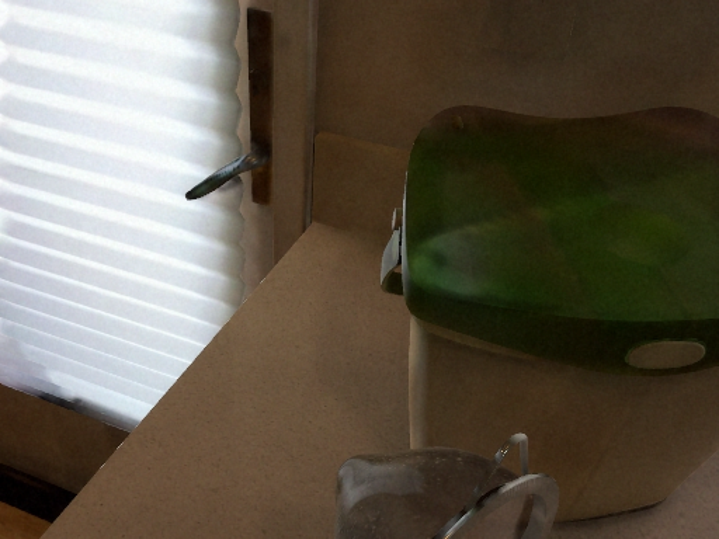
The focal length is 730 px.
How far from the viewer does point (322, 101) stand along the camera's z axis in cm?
76.1

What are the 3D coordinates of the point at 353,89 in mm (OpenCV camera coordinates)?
(-6, -184, 740)

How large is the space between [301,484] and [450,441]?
0.445ft

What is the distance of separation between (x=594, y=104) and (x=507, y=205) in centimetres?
28.3

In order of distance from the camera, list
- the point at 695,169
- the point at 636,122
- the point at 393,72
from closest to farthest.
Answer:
the point at 695,169
the point at 636,122
the point at 393,72

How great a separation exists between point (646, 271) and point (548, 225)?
6.0 centimetres

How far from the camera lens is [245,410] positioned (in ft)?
1.93

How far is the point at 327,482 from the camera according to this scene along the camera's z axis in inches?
21.11

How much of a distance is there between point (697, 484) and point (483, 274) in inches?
12.05

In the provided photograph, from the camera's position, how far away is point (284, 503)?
519 mm

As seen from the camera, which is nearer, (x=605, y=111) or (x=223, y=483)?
(x=223, y=483)

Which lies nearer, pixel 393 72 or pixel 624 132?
pixel 624 132

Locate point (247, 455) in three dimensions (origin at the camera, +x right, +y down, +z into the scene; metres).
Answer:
(-0.085, 0.141, 0.551)

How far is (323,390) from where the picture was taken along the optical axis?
0.61m

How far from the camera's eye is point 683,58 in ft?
2.01

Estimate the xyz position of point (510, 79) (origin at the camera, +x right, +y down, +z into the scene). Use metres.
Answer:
(0.141, -0.177, 0.676)

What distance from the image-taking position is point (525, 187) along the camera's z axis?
45.0 cm

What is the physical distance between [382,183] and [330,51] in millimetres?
143

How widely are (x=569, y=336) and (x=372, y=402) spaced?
0.867 ft

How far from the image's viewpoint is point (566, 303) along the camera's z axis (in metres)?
0.37

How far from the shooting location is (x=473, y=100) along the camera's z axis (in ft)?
2.30

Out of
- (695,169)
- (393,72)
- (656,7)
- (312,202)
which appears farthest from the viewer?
(312,202)

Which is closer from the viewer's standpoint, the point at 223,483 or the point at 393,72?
the point at 223,483
